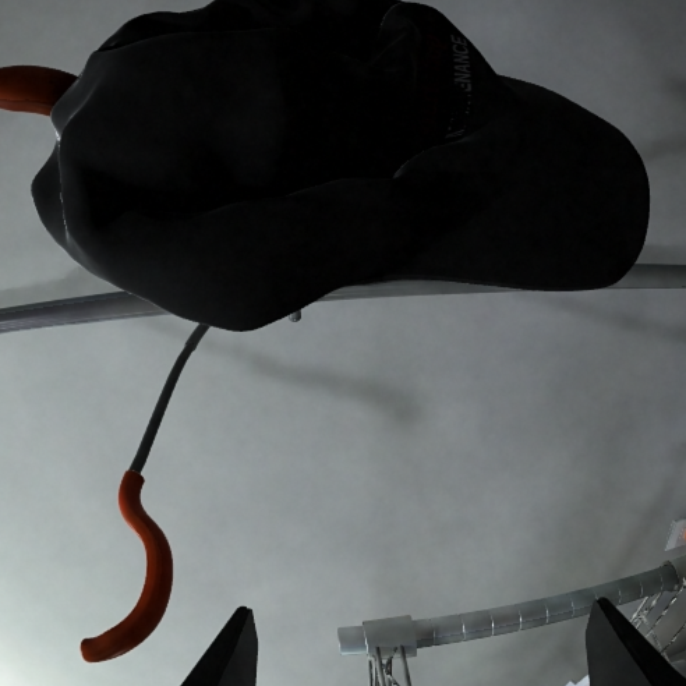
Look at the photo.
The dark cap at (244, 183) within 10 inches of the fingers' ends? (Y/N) Y
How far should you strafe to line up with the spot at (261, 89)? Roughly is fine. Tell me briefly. 2 inches left.
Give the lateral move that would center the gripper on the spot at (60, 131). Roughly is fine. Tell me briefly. 5 inches left, approximately.
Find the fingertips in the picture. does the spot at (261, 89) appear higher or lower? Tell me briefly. In the picture, the spot at (261, 89) appears higher than the fingertips.
